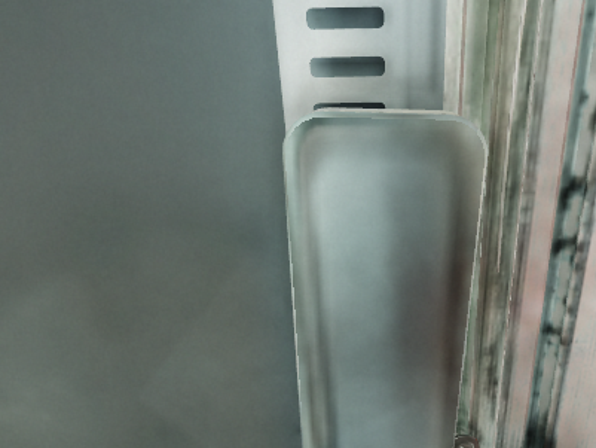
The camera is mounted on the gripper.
Input: Using depth, how far is the pale case at (363, 359) from point (115, 177)?
1. 26.3 centimetres 2. 9.0 centimetres 3. 5.3 centimetres 4. 15.4 centimetres
Output: 2. 9.0 centimetres
Input: For my depth test, please say which of the pale case at (363, 359) and point (115, 177) is the farther object.
1. point (115, 177) 2. the pale case at (363, 359)
Output: 1. point (115, 177)
Input: what is distance of point (583, 225) to the camera
1. 23.7 centimetres 2. 3.0 centimetres 3. 11.8 centimetres 4. 5.9 centimetres
Output: 3. 11.8 centimetres
Input: Tell me which of point (188, 366) and point (376, 34) is more distant from the lens.
1. point (376, 34) 2. point (188, 366)
Output: 2. point (188, 366)
Input: Estimate, in the real 3D scene, the distance from point (376, 34) to point (210, 110).
1. 0.8 centimetres 2. 2.7 centimetres 3. 1.4 centimetres 4. 5.0 centimetres
Output: 4. 5.0 centimetres
Input: How far away does point (333, 395) sit from the point where this was shot?
1. 12.3 centimetres 2. 5.7 centimetres 3. 2.7 centimetres
Output: 1. 12.3 centimetres
Input: Please report the distance between the lens and point (143, 34).
1. 12.9 centimetres 2. 21.5 centimetres
Output: 1. 12.9 centimetres
Input: What's the depth of point (210, 110) in this frame?
1. 13.1 centimetres 2. 6.1 centimetres 3. 2.9 centimetres
Output: 1. 13.1 centimetres
